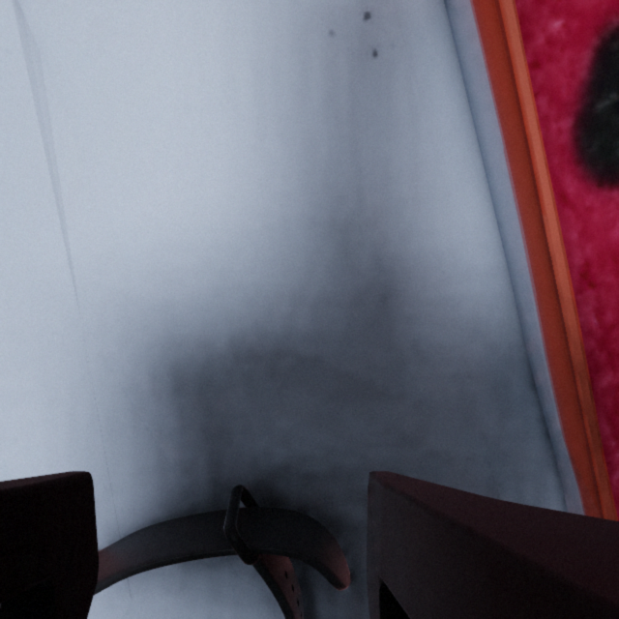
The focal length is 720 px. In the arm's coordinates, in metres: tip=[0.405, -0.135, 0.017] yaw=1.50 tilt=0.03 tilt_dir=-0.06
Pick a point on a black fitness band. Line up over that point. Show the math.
Black fitness band: pixel (234, 531)
Spot straight below the gripper: (265, 352)
Gap right in the image ≈ -0.005 m
Gap up in the image ≈ -0.030 m
Image right, in the arm's axes = (cos(yaw), sin(yaw)) = (cos(1.50), sin(1.50)) = (0.071, 0.997)
Image up, in the arm's axes = (-sin(yaw), cos(yaw)) = (-0.997, 0.071)
Move = gap right × image right + gap up × image up = -0.005 × (0.071, 0.997) + (-0.030) × (-0.997, 0.071) = (0.030, -0.007) m
Target = tip + move = (0.405, -0.135) + (0.030, -0.007) = (0.435, -0.142) m
Length of the move = √(0.030² + (-0.007)²) = 0.031 m
Lined up before moving (within 0.02 m)? 0.031 ≥ 0.02, so no
